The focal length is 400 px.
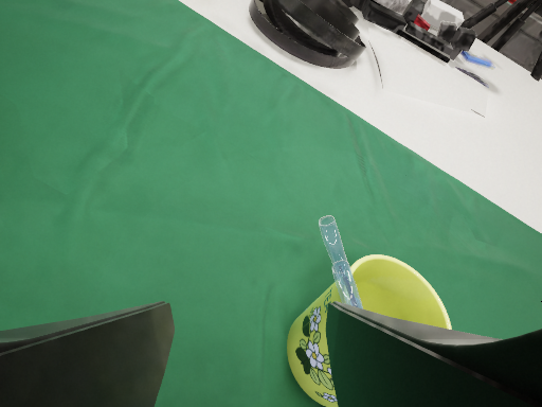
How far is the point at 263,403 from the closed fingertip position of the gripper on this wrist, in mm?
211

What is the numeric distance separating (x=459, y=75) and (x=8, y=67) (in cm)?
91.2

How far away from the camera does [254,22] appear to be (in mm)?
709

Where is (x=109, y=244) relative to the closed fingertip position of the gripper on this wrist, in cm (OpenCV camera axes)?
(-12.2, 0.1, 20.7)

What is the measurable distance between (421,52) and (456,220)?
578mm

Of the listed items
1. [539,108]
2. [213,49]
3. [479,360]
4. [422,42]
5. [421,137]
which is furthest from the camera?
[539,108]

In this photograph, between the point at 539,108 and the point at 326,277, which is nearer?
the point at 326,277

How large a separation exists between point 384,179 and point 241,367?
1.068 ft

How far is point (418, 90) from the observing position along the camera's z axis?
812 millimetres

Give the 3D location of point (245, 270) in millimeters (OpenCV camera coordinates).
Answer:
(-23, 59, 354)

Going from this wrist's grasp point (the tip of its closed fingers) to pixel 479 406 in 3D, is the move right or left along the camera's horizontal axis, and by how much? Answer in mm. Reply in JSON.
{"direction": "right", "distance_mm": 24}

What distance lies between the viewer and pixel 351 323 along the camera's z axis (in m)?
0.082

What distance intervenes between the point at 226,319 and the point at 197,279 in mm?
41

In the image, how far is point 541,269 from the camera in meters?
0.548

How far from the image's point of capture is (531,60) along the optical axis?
5.166 feet

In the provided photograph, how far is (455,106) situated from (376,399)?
88.7 centimetres

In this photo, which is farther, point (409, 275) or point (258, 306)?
point (258, 306)

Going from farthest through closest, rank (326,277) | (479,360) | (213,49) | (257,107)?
(213,49) > (257,107) > (326,277) > (479,360)

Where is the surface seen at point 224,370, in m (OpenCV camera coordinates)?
(-0.034, 0.122, 0.297)

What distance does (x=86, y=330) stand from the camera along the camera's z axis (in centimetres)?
6.4

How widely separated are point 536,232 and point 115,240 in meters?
0.592

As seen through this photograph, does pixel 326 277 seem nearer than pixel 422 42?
Yes

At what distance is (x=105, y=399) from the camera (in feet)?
0.235

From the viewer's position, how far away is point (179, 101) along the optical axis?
46.0cm

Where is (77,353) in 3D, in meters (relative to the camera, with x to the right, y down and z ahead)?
(-0.029, 0.023, 0.062)

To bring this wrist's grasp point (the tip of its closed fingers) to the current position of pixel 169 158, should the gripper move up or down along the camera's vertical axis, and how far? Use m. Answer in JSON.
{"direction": "up", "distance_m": 0.076}

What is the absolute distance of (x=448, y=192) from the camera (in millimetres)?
575
